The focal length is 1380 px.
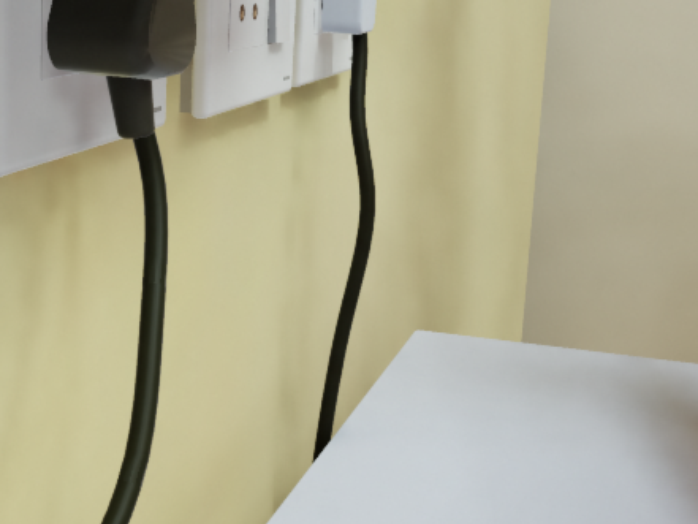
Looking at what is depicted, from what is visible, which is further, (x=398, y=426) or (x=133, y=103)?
(x=398, y=426)

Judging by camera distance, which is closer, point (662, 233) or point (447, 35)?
point (447, 35)

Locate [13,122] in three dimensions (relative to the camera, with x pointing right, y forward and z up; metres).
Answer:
(-0.080, 0.333, 0.033)

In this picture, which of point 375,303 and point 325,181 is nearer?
point 325,181

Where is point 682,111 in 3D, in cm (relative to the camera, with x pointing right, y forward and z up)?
(52.0, 214.5, 23.4)

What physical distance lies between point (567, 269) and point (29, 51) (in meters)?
1.94

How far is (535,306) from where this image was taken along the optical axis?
2.25 metres

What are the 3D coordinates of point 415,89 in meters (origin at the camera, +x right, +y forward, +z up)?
(0.046, 0.961, 0.119)

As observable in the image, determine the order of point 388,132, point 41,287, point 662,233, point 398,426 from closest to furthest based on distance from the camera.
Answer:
point 41,287, point 398,426, point 388,132, point 662,233

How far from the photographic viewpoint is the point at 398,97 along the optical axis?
0.90 metres

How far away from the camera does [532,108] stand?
201.2 cm

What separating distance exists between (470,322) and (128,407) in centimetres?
103.3

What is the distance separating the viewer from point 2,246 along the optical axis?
1.156 ft

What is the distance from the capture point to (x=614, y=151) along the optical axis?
2178 mm

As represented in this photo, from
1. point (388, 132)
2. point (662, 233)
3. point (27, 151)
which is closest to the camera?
point (27, 151)

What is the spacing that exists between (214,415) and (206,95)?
5.61 inches

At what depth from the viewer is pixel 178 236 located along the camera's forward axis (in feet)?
1.60

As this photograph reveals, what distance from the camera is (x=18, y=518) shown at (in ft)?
1.24

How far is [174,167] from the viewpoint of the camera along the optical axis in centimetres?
47.7

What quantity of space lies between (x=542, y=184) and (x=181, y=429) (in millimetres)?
1750

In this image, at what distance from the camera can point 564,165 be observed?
219.8 cm

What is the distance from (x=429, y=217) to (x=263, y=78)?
56.1 centimetres

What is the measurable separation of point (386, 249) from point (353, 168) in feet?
0.47
